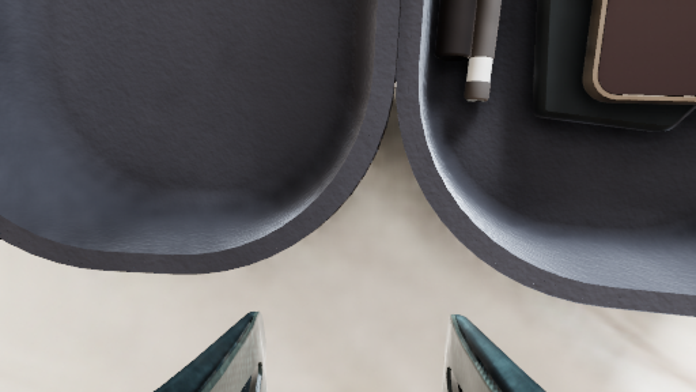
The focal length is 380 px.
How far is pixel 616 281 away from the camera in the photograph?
0.413ft

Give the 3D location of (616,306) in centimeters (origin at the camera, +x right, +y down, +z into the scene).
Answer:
(8.6, 3.6, 12.2)

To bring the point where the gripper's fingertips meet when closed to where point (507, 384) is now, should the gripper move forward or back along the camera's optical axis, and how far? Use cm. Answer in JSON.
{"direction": "back", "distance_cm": 3.2}

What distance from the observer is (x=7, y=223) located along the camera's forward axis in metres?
0.130

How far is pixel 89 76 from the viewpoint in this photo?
0.167m

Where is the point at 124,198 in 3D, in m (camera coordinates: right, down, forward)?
(-0.100, 0.001, 0.171)

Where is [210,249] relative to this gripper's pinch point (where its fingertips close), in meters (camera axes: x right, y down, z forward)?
(-0.050, -0.017, 0.037)

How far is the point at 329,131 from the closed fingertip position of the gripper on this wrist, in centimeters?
9.5

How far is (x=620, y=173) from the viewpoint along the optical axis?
0.514 ft

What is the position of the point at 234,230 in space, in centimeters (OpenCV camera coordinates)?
(-4.6, 1.4, 15.5)

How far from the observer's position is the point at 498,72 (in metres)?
0.158

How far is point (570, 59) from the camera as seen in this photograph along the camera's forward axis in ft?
0.469

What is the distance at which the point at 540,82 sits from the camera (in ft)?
0.483

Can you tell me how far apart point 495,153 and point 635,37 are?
60 mm

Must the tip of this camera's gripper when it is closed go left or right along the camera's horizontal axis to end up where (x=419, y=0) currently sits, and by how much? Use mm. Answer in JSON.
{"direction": "right", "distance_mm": 21}

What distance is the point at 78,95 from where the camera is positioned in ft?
0.552

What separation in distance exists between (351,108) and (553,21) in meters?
0.083

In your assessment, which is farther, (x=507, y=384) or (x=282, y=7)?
(x=282, y=7)

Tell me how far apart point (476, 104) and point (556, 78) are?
3.1 centimetres

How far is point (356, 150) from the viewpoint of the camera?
125 millimetres

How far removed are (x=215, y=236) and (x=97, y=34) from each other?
10.2cm

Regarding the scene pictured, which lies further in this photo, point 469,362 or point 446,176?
point 446,176

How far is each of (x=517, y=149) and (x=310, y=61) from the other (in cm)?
9.6

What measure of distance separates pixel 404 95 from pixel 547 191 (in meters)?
0.084

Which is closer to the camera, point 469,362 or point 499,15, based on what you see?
point 469,362
